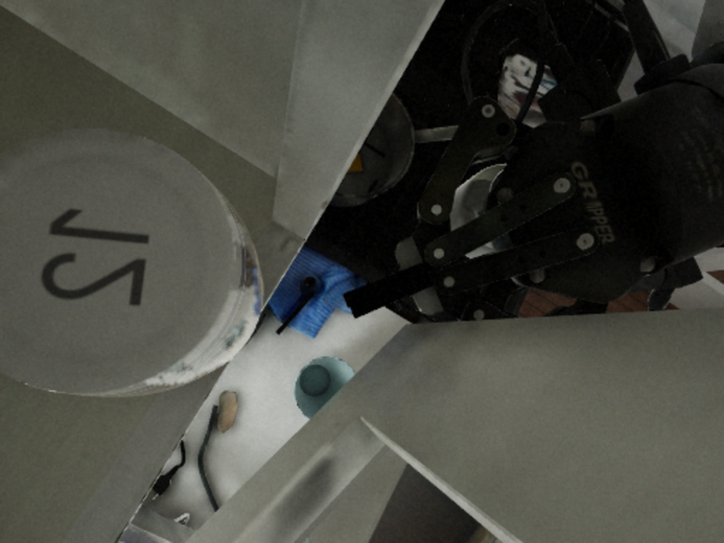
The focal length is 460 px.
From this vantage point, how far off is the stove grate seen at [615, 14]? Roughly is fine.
0.93 m
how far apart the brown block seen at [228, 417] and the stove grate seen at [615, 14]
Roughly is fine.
1.05 m
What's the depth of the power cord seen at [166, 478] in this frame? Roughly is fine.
0.66 m
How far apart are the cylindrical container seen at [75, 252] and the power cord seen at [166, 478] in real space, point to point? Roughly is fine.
0.66 m
